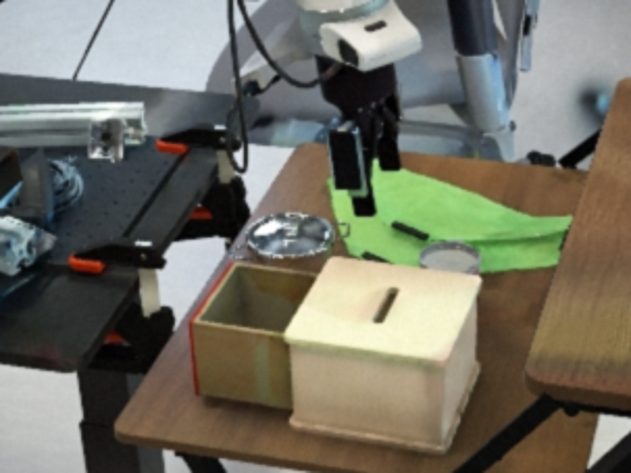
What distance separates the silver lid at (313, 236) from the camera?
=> 1.71 meters
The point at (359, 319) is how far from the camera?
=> 1.43 meters
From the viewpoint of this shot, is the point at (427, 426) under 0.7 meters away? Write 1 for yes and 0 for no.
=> 0
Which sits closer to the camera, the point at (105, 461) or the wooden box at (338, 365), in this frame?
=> the wooden box at (338, 365)
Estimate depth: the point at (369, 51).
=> 1.41 meters
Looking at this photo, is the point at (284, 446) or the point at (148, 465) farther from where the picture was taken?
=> the point at (148, 465)
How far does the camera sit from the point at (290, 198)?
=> 1.86 meters
